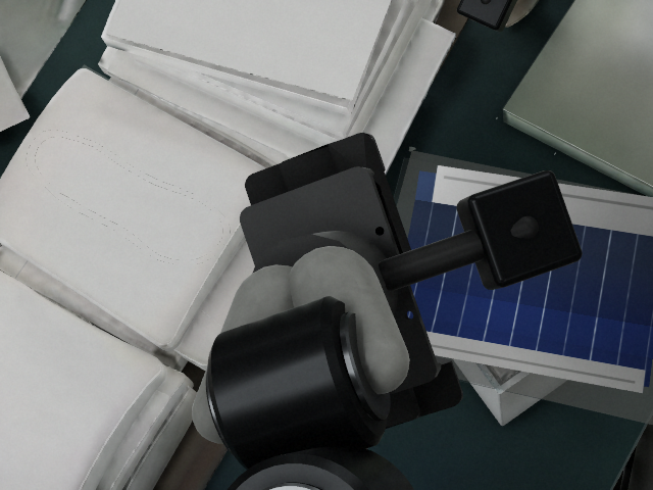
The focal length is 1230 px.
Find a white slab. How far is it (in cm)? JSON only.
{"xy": [178, 163], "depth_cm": 111.4}
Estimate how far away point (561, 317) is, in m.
0.952
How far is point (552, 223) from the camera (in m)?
0.526
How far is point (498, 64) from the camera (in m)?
1.181
